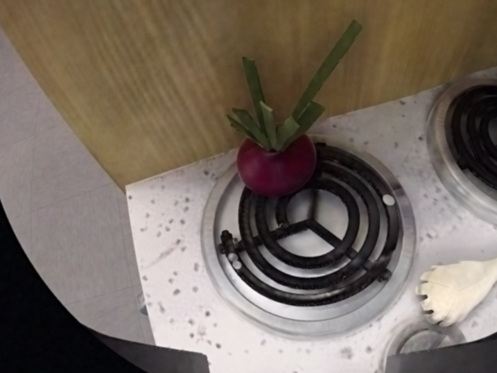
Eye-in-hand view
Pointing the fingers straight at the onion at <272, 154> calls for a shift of 1.6 cm left and 5.1 cm up.
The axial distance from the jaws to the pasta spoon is 7.0 cm.
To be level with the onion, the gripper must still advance 11.2 cm.
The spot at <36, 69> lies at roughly 14.3 cm from the camera.
